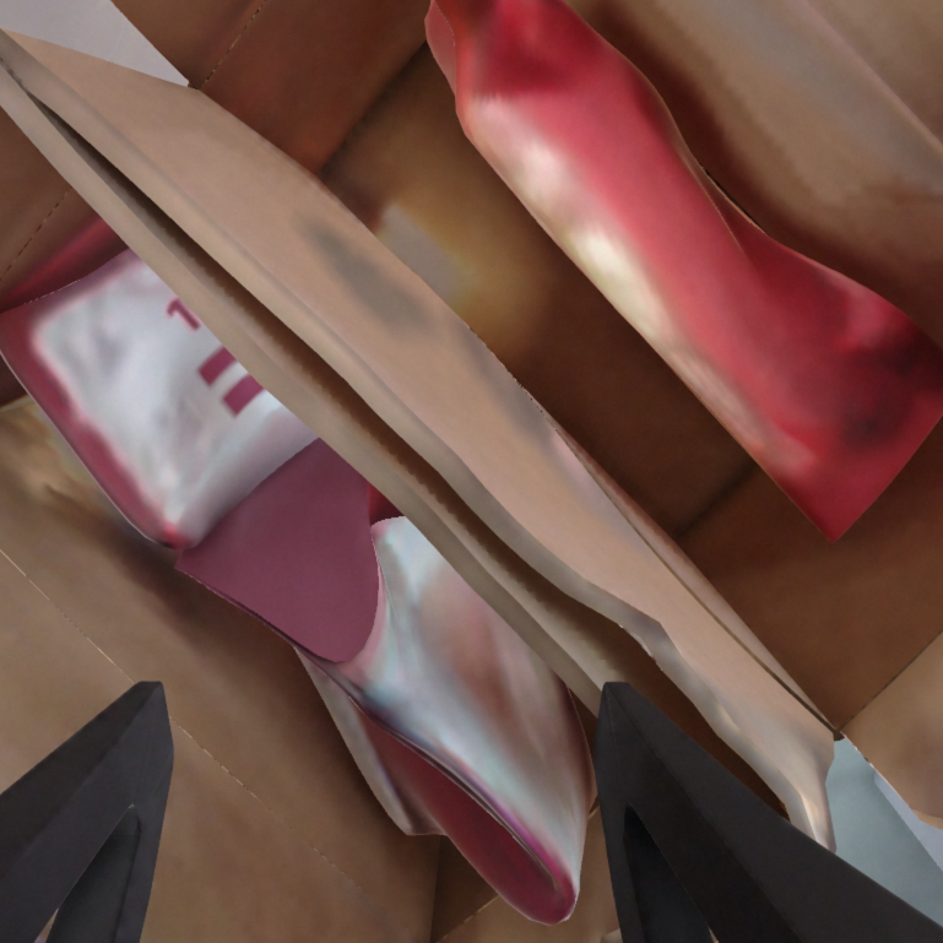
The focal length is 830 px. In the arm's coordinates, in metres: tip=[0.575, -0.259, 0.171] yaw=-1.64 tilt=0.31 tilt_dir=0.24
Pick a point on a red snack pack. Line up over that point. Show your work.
Red snack pack: at (564, 155)
Spot straight below the gripper: (433, 500)
Gap right in the image ≈ 0.031 m
Gap up in the image ≈ 0.088 m
Image right, in the arm's axes = (cos(yaw), sin(yaw)) = (cos(-1.64), sin(-1.64)) = (-0.069, -0.998)
Image up, in the arm's axes = (-sin(yaw), cos(yaw)) = (0.998, -0.069)
Move = gap right * image right + gap up * image up = 0.031 * (-0.069, -0.998) + 0.088 * (0.998, -0.069) = (0.086, -0.037) m
Target = tip + move = (0.575, -0.259) + (0.086, -0.037) = (0.661, -0.296) m
Length of the move = sqrt(0.086^2 + (-0.037)^2) = 0.094 m
Lined up to begin with (within 0.02 m)? 0.094 >= 0.02, so no
